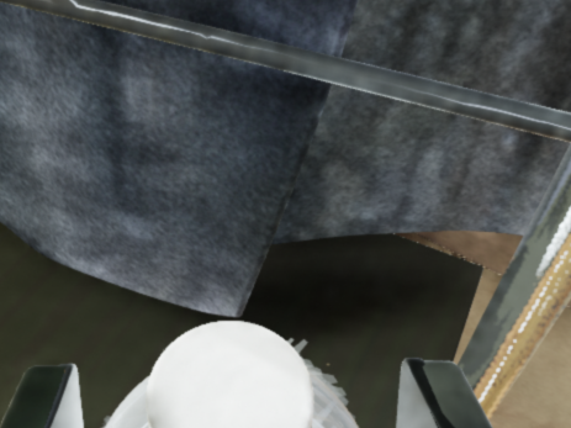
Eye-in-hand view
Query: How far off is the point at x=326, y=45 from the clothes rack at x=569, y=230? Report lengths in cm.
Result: about 10 centimeters
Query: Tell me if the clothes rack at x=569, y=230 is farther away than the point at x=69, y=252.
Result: nope
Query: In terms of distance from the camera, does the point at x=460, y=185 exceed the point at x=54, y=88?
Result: yep
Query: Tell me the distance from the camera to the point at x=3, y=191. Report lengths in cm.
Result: about 32 centimeters
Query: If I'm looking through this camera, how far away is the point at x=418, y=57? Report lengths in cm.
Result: about 29 centimeters
